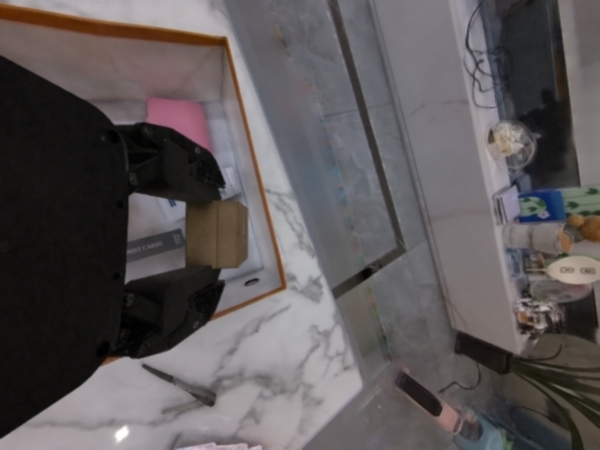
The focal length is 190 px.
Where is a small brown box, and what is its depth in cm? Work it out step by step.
Position in the image: (219, 237)
Edges: (216, 200), (216, 269)
Apparent size = 269 - 200 = 69 px
True size ≈ 5.7 cm
Depth = focal length · true size / apparent size = 190 · 5.7 / 69 = 15.7 cm
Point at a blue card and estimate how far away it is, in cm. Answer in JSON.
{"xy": [555, 205], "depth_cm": 83.6}
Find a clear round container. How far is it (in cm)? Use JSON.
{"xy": [505, 142], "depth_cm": 82.3}
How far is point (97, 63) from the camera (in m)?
0.20
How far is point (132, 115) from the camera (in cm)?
26.6
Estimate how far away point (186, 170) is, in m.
0.12
